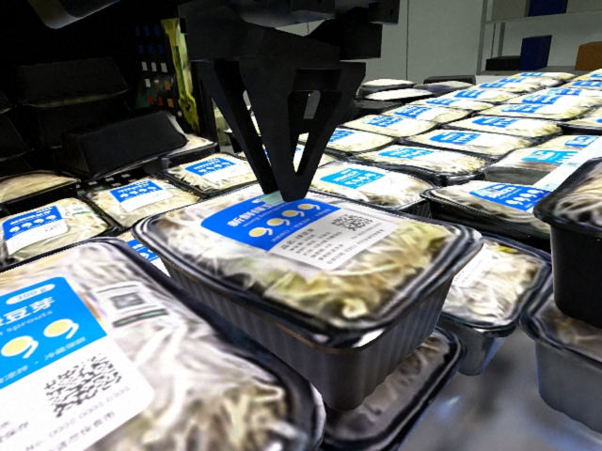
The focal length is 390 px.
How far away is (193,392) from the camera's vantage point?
0.368 ft

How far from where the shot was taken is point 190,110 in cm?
70.4

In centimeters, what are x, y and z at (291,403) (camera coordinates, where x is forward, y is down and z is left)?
(11.4, 5.1, 0.3)

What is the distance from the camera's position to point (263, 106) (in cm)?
18.1

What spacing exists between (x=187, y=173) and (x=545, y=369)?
0.50 m

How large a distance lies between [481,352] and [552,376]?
0.04 m

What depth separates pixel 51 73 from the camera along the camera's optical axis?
67.8 centimetres

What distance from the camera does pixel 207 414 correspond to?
0.349ft

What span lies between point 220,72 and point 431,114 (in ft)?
2.29

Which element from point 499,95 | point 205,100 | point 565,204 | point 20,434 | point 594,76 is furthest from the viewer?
point 594,76

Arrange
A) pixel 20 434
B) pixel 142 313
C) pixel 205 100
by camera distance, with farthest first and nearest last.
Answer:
pixel 205 100 → pixel 142 313 → pixel 20 434

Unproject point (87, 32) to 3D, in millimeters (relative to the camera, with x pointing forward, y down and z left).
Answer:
(817, -402, 443)

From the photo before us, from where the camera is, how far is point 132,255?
0.21 meters

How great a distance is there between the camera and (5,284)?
17.3 centimetres

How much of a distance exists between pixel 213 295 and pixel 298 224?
6.2cm

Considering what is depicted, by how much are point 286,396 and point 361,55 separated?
0.497 ft

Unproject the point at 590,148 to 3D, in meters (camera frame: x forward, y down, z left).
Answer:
(0.464, -0.090, -0.341)

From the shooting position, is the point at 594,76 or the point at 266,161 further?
the point at 594,76

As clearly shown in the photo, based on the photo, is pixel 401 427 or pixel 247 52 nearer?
pixel 247 52

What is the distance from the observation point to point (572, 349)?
0.22 metres

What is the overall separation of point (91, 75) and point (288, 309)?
2.412 ft

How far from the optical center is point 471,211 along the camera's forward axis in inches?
15.04

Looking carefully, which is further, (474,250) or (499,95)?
(499,95)
